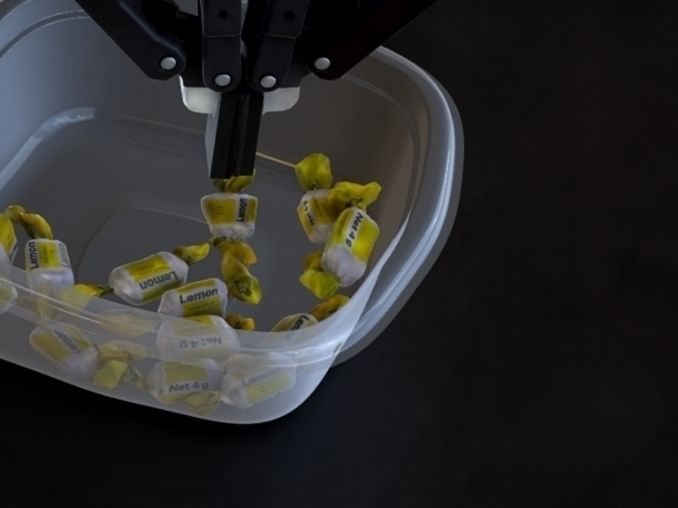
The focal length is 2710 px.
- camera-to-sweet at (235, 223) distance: 90.1 cm
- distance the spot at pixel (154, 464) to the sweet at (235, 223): 10.3 cm
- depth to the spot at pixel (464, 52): 99.9 cm
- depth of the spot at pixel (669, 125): 98.1 cm
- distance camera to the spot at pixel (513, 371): 88.1 cm
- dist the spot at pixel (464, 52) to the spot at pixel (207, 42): 18.0 cm
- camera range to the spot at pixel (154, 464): 83.3 cm
